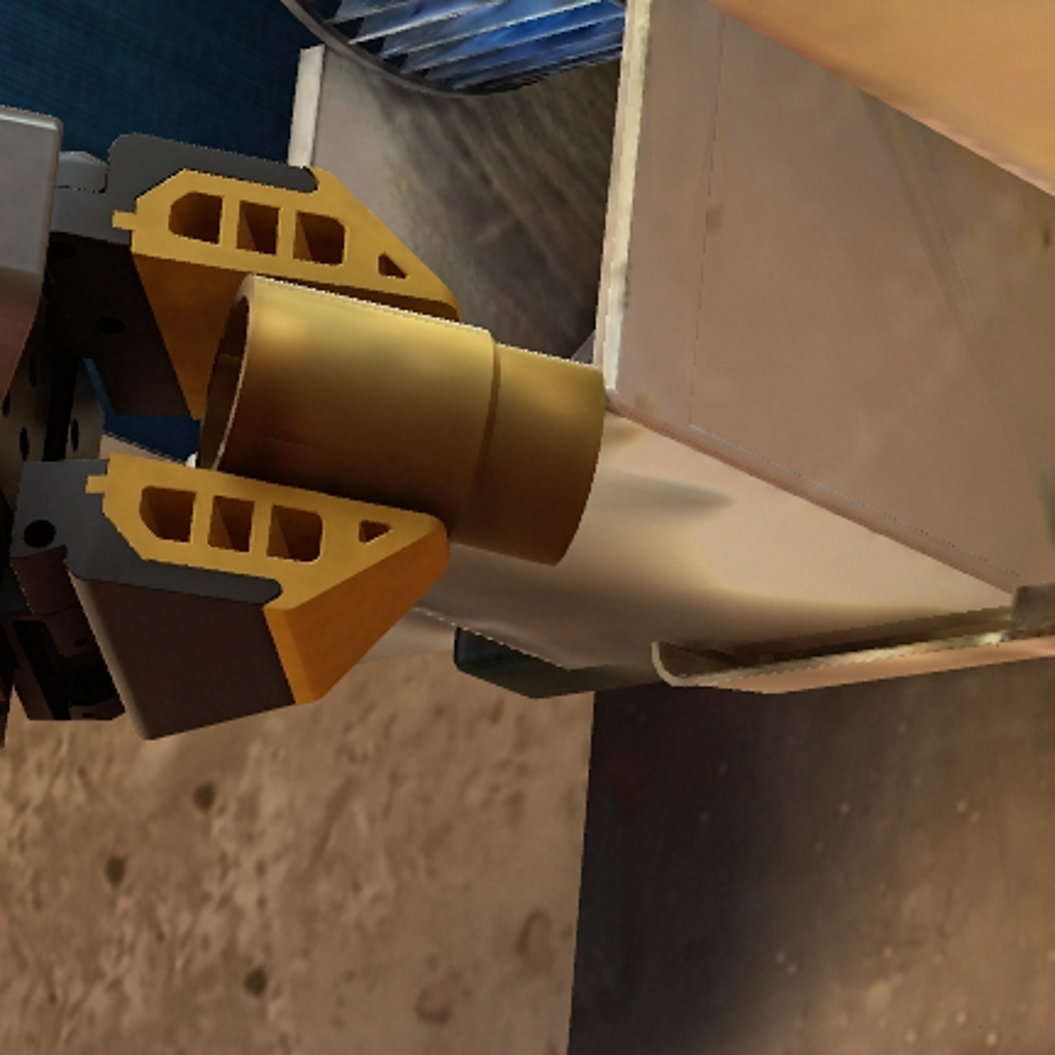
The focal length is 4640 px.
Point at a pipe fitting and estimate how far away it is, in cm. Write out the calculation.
Location: (389, 382)
Endpoints: (215, 361), (593, 474)
Size in the image = √((593 - 215)² + (474 - 361)²) = 395 px
Actual size ≈ 7.6 cm
Distance = focal length × actual size / size in the image = 4640 × 7.6 / 395 = 89.3 cm
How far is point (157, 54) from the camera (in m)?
1.124
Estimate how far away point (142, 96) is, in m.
1.119
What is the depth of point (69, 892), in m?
2.351
